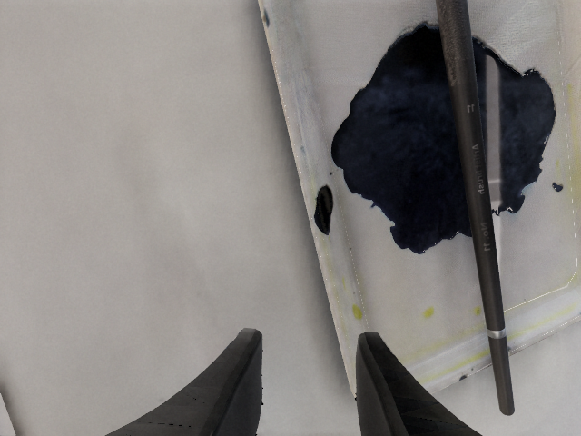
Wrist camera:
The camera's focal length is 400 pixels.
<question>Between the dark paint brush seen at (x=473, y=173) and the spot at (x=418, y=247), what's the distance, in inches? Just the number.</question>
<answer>1.9</answer>
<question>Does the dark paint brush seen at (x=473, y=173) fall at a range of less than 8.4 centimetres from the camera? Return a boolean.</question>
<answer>False</answer>
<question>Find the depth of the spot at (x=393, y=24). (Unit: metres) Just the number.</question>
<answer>0.197</answer>
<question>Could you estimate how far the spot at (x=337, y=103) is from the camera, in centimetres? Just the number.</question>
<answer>19.3</answer>
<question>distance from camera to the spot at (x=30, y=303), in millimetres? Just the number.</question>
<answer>164</answer>
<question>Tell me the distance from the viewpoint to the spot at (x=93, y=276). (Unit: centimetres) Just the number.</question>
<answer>17.0</answer>
